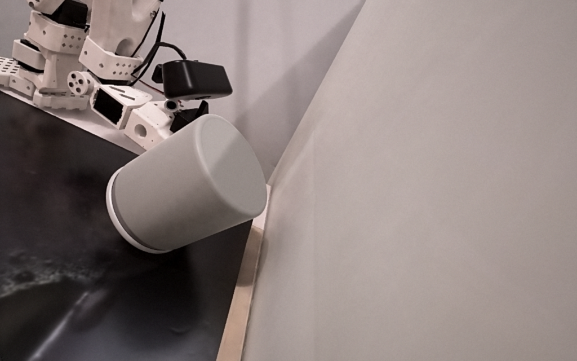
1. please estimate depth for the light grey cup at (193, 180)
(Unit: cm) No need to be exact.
About 20cm.
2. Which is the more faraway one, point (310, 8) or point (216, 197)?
Point (310, 8).
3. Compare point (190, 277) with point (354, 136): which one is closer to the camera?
Point (354, 136).
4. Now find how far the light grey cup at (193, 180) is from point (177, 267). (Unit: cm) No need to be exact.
About 10cm.
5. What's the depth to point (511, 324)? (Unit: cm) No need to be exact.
About 6cm.
